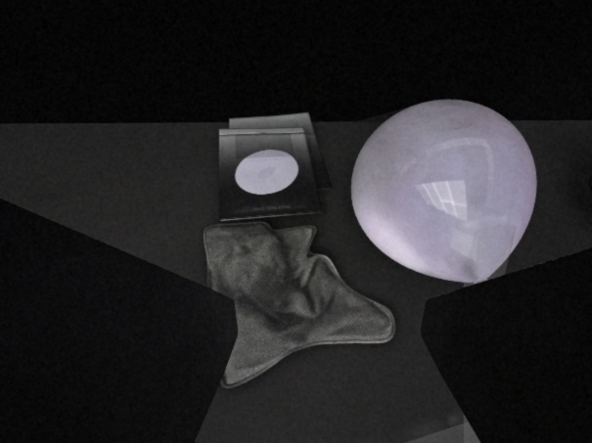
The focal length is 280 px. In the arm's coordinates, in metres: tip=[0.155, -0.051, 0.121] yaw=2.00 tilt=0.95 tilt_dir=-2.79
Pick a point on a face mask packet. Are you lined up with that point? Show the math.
Face mask packet: pixel (257, 162)
Where the gripper would land if lowered vertically: (295, 382)
Gap right in the image ≈ -0.061 m
Gap up in the image ≈ 0.265 m
Image right, in the arm's axes = (cos(yaw), sin(yaw)) = (cos(2.00), sin(2.00)) = (-0.416, 0.909)
Image up, in the arm's axes = (-sin(yaw), cos(yaw)) = (-0.909, -0.416)
Move = gap right × image right + gap up × image up = -0.061 × (-0.416, 0.909) + 0.265 × (-0.909, -0.416) = (-0.216, -0.166) m
New position = tip + move = (0.155, -0.051) + (-0.216, -0.166) = (-0.061, -0.217) m
Distance to move = √((-0.216)² + (-0.166)²) = 0.272 m
Lined up (within 0.02 m)? 0.272 ≥ 0.02, so no
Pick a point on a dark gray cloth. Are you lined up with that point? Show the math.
Dark gray cloth: pixel (266, 296)
Where the gripper would land if lowered vertically: (295, 382)
Gap right in the image ≈ -0.033 m
Gap up in the image ≈ 0.078 m
Image right, in the arm's axes = (cos(yaw), sin(yaw)) = (cos(2.00), sin(2.00)) = (-0.416, 0.909)
Image up, in the arm's axes = (-sin(yaw), cos(yaw)) = (-0.909, -0.416)
Move = gap right × image right + gap up × image up = -0.033 × (-0.416, 0.909) + 0.078 × (-0.909, -0.416) = (-0.057, -0.062) m
New position = tip + move = (0.155, -0.051) + (-0.057, -0.062) = (0.098, -0.113) m
Distance to move = √((-0.057)² + (-0.062)²) = 0.084 m
Lined up (within 0.02 m)? 0.084 ≥ 0.02, so no
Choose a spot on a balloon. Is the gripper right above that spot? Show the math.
Balloon: pixel (441, 176)
Where the gripper would land if lowered vertically: (295, 382)
Gap right in the image ≈ 0.103 m
Gap up in the image ≈ 0.132 m
Image right, in the arm's axes = (cos(yaw), sin(yaw)) = (cos(2.00), sin(2.00)) = (-0.416, 0.909)
Image up, in the arm's axes = (-sin(yaw), cos(yaw)) = (-0.909, -0.416)
Move = gap right × image right + gap up × image up = 0.103 × (-0.416, 0.909) + 0.132 × (-0.909, -0.416) = (-0.163, 0.039) m
New position = tip + move = (0.155, -0.051) + (-0.163, 0.039) = (-0.008, -0.012) m
Distance to move = √((-0.163)² + 0.039²) = 0.168 m
Lined up (within 0.02 m)? 0.168 ≥ 0.02, so no
